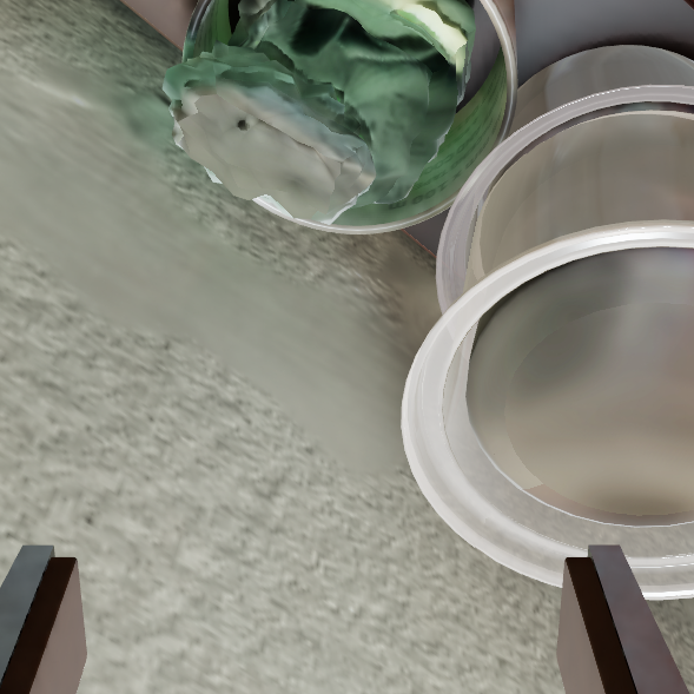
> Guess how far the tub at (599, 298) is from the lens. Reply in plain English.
Roughly 26.5 cm.
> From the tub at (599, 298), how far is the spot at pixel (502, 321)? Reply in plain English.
I get 2.3 cm.
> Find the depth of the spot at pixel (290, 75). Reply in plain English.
29.6 cm, roughly.
